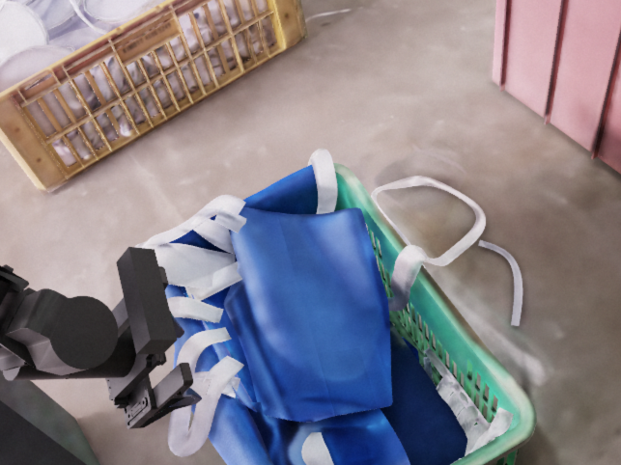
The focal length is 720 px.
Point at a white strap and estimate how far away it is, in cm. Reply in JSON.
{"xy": [457, 252], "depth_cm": 121.7}
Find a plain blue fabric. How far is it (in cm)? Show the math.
Pixel: (327, 303)
Opposite edges: (228, 316), (389, 310)
Size in pixels = √((389 − 228)² + (316 − 310)²) = 161 px
Actual size ≈ 23.2 cm
Depth = focal length × actual size ÷ size in pixels = 720 × 23.2 ÷ 161 = 103.8 cm
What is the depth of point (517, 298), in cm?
121.6
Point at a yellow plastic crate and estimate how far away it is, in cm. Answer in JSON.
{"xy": [43, 174], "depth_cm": 154.4}
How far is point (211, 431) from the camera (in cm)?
93.8
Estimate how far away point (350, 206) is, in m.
1.160
